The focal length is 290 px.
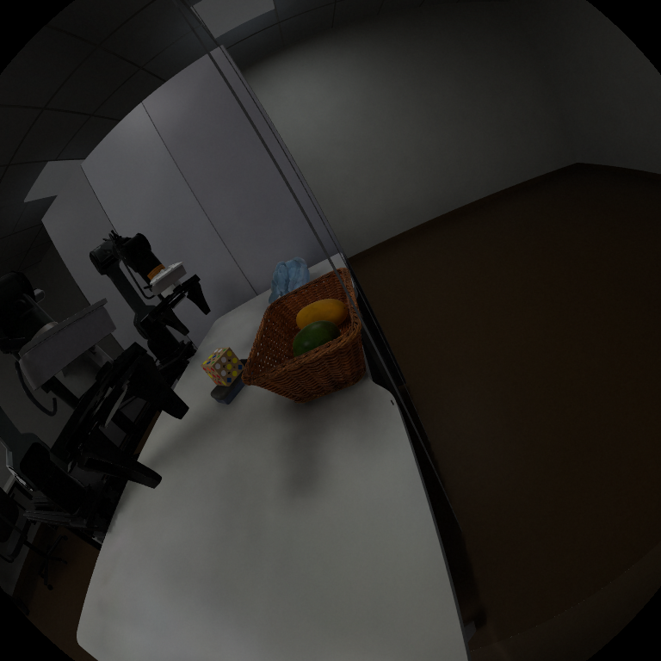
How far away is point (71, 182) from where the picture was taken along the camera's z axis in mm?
799

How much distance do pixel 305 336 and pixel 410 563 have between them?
33.6cm

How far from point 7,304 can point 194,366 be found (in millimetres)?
714

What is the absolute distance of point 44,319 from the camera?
0.171 m

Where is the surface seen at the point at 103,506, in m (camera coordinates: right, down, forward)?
(-0.534, 0.414, 0.437)

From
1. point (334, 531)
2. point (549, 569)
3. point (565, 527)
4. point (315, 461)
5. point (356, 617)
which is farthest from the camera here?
point (565, 527)

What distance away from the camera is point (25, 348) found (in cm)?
10.5

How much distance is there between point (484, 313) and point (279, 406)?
1.468 meters

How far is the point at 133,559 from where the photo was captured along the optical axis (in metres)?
0.278

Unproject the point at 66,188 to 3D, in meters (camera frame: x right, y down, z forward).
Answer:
(-1.212, -0.650, 0.809)

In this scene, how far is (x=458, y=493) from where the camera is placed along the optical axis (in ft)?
2.714

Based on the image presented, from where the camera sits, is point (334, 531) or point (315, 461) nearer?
point (334, 531)

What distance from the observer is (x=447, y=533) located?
728mm

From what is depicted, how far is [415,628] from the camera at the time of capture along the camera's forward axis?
12.7cm

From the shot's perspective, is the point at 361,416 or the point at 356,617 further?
the point at 361,416

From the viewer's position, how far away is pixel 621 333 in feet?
2.799

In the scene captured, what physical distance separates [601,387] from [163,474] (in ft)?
4.722
